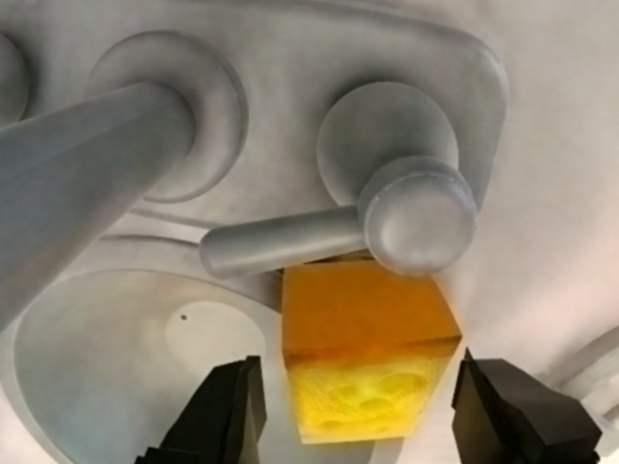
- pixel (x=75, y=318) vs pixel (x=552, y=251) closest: Pixel (x=552, y=251).
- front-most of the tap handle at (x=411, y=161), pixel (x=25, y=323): The tap handle at (x=411, y=161).
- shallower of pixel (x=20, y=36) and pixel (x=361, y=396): Pixel (x=20, y=36).
